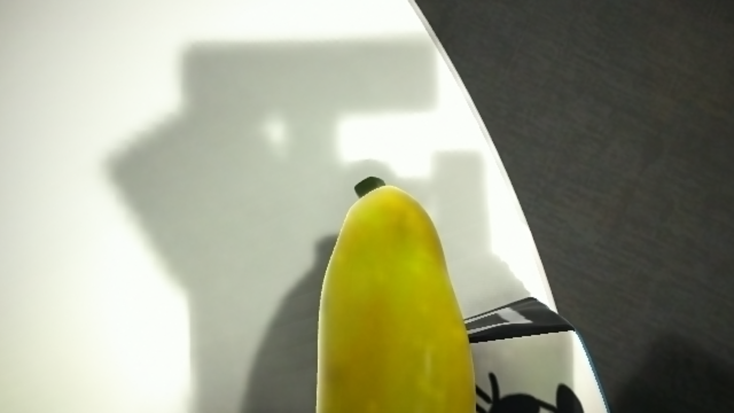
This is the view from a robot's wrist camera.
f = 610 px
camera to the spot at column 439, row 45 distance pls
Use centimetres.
25.5

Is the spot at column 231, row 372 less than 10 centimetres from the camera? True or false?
false

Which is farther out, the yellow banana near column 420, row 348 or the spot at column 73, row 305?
spot at column 73, row 305

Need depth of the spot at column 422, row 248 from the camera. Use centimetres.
15.6

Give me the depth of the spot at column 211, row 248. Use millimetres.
255

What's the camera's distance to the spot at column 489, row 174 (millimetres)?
252

